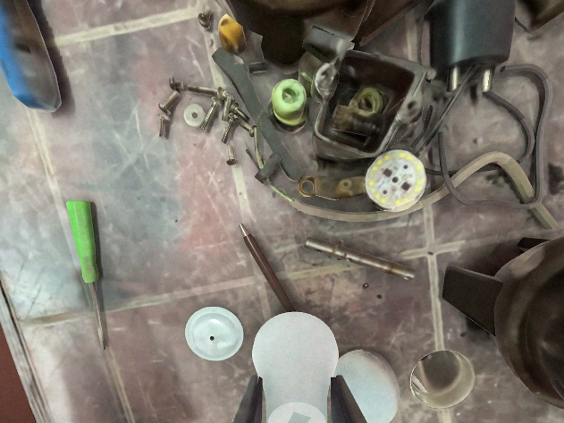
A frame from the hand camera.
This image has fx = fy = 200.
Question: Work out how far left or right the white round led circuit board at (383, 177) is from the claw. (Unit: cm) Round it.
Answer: right 6 centimeters

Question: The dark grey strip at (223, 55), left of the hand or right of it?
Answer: left

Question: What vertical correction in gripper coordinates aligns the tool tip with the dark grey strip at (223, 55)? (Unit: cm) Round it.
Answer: up 22 centimeters

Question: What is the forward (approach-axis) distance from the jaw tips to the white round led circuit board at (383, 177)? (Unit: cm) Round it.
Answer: ~2 centimeters

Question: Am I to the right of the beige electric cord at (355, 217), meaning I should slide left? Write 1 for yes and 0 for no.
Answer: 0

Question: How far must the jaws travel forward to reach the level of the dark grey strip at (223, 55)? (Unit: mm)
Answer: ~12 millimeters

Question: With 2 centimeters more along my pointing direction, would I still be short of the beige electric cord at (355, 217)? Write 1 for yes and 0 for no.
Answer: 1

